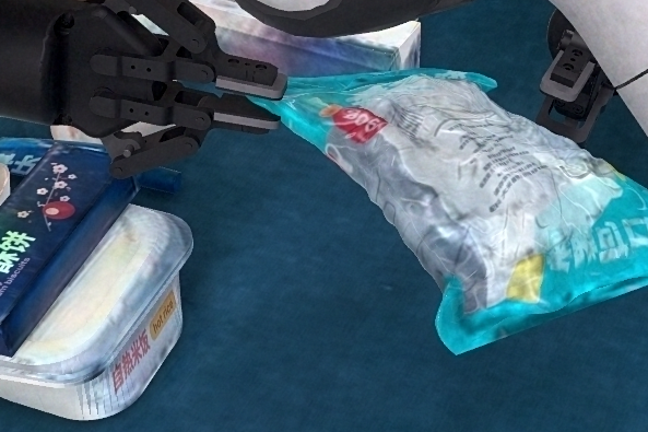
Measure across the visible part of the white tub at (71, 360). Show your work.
Physical size: about 15.6 cm
Opposite edges: (41, 409), (191, 233)
Apparent size = sqrt((191 - 41)^2 + (409 - 233)^2) = 231 px
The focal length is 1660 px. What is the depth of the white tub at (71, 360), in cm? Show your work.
Depth = focal length * physical size / apparent size = 1660 * 15.6 / 231 = 112.1 cm
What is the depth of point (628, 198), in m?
0.944
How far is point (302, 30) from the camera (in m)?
0.631
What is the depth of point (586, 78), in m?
0.959
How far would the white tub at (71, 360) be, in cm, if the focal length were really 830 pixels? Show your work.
Depth = focal length * physical size / apparent size = 830 * 15.6 / 231 = 56.1 cm
